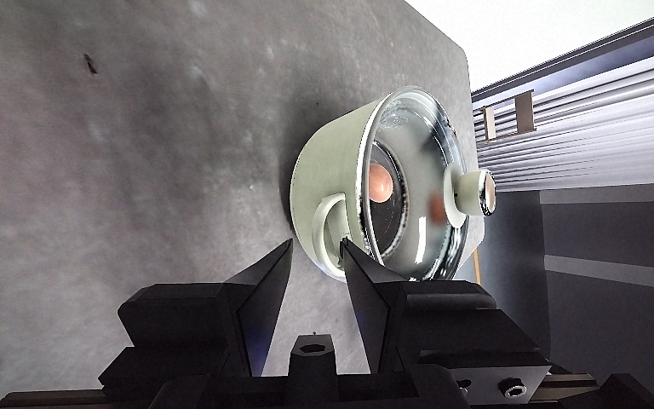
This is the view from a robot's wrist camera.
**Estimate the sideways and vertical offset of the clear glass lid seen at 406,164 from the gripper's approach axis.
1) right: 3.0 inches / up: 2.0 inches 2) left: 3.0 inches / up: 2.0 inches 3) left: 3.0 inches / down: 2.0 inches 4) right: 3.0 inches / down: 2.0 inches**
1

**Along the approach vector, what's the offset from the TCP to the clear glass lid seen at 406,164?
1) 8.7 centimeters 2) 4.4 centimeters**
2

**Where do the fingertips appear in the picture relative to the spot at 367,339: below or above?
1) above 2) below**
1

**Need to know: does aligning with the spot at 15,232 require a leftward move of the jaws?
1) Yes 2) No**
1

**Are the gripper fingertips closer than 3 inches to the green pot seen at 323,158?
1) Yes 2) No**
2

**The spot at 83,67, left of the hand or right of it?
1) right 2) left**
2

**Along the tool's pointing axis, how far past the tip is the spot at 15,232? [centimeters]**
0.9 centimeters.

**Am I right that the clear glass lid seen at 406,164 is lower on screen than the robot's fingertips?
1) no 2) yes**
1

